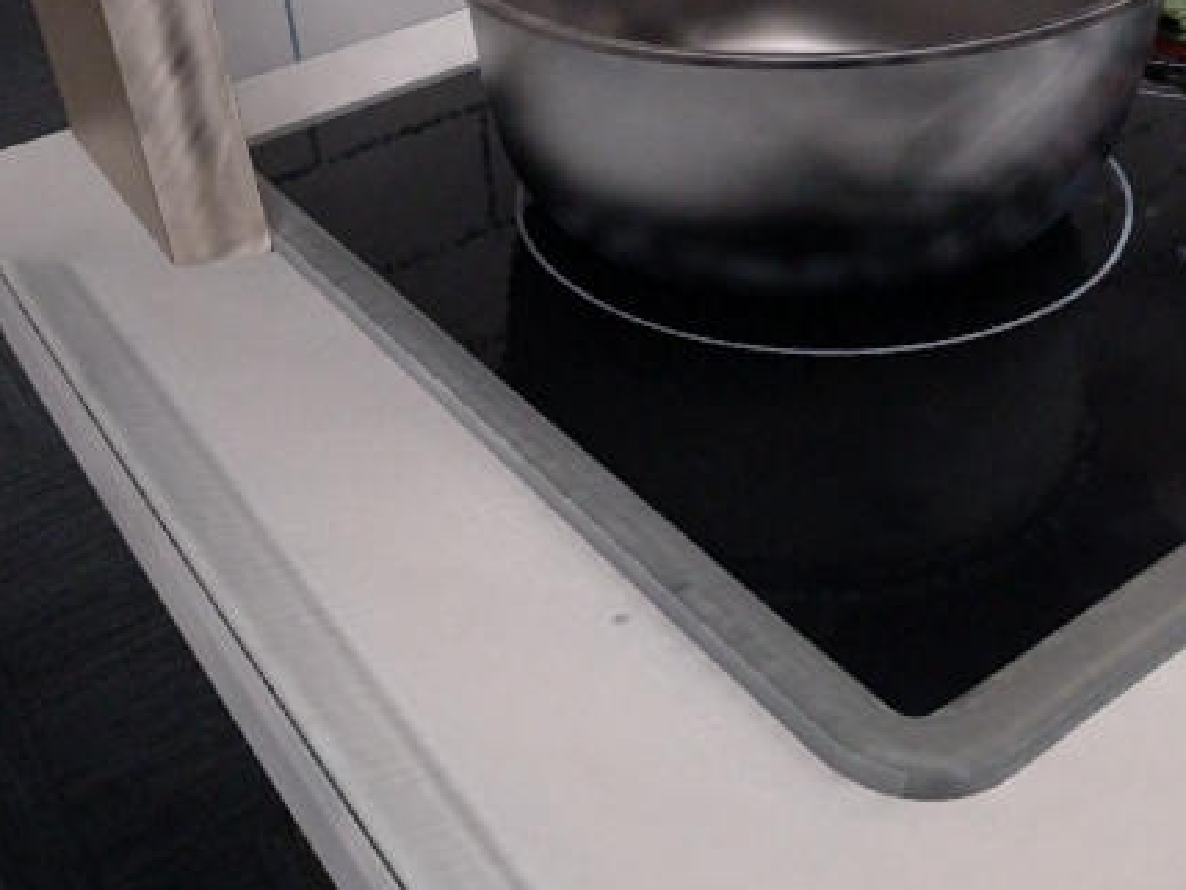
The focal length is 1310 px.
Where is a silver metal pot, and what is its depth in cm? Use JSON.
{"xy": [938, 62], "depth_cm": 16.9}
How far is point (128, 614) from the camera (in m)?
1.060
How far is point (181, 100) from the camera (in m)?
0.224
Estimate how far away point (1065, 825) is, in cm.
13.5
